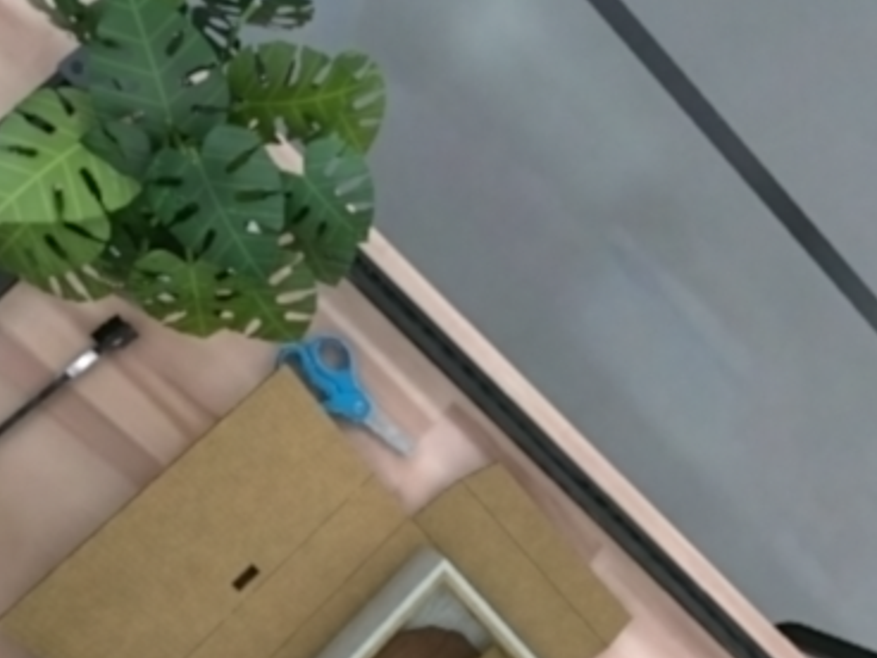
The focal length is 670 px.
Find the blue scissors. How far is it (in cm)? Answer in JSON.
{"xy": [356, 401], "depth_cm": 48.4}
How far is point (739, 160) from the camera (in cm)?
160.9
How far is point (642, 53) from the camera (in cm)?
155.4
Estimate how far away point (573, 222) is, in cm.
148.9
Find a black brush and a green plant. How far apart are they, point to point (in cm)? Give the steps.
Black brush: pixel (125, 334), depth ≈ 45.1 cm
Green plant: pixel (201, 215), depth ≈ 26.9 cm
Difference across the image ≈ 10.4 cm
Depth difference = 45.1 − 26.9 = 18.2 cm
Total distance = √(difference across the image² + depth difference²) = √(10.4² + 18.2²) = 21.0 cm
